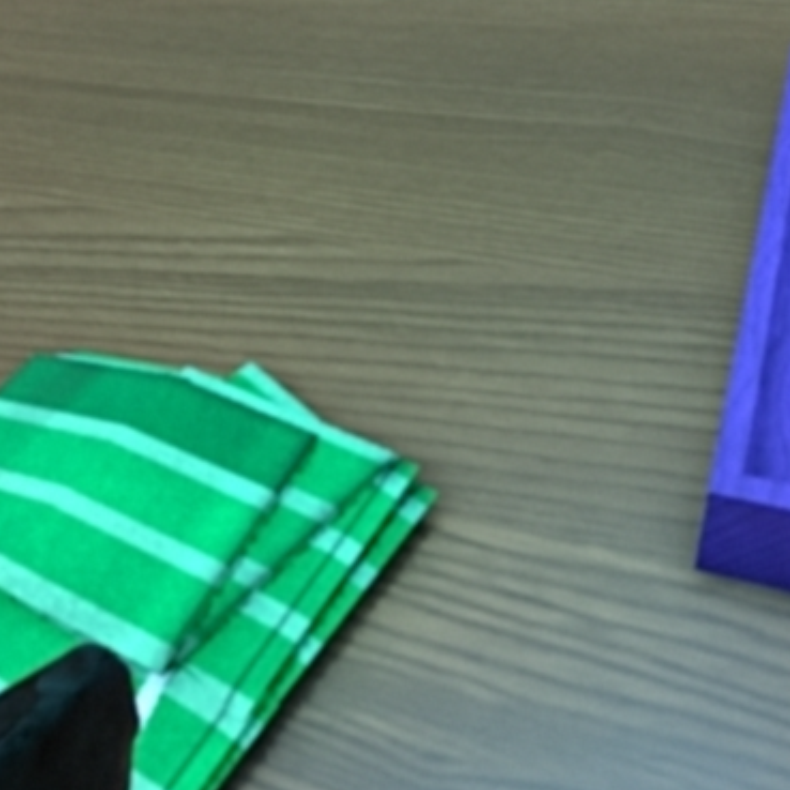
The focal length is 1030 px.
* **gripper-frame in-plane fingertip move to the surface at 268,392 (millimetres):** 78 left, 86 down
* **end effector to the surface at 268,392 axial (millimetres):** 227
